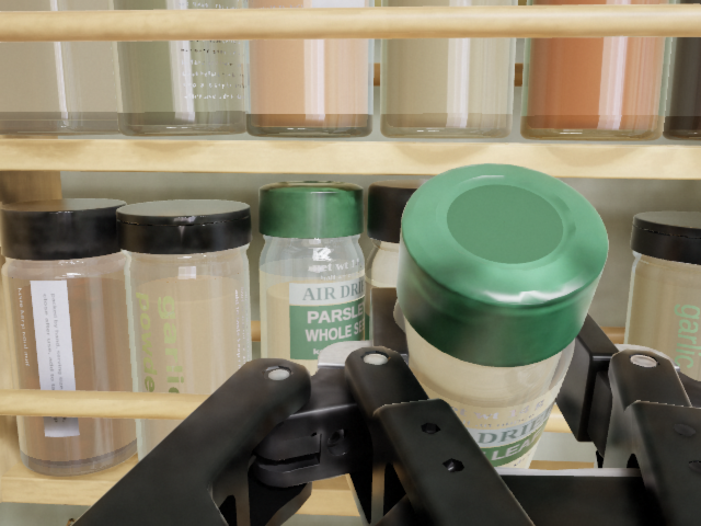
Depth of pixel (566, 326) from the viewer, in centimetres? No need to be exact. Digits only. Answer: 12
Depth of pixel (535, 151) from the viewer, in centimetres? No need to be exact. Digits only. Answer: 23
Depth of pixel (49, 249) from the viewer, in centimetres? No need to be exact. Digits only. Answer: 24
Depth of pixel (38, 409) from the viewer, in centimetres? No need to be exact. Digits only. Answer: 23
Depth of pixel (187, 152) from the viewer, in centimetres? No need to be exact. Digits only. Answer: 23
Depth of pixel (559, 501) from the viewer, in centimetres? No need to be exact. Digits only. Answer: 9
